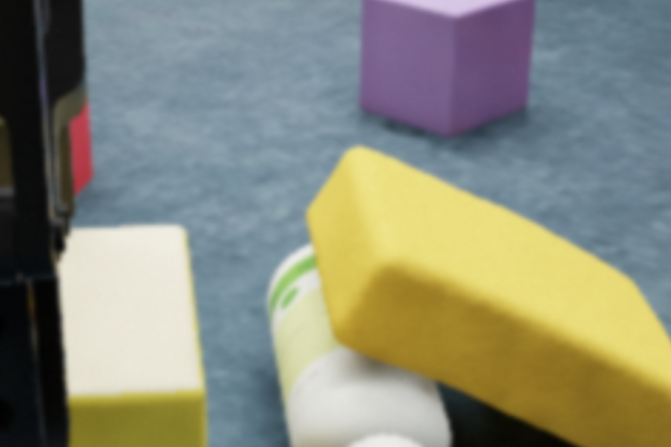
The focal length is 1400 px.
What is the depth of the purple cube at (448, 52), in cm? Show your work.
Physical size: about 7.0 cm
Edge pixels: (361, 45), (531, 59)
Size in pixels = sqrt((531 - 361)^2 + (59 - 45)^2) = 171 px
Distance = focal length * physical size / size in pixels = 1400 * 7.0 / 171 = 57.3 cm
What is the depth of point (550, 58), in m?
0.649
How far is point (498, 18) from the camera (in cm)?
55.3
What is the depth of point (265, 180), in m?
0.521
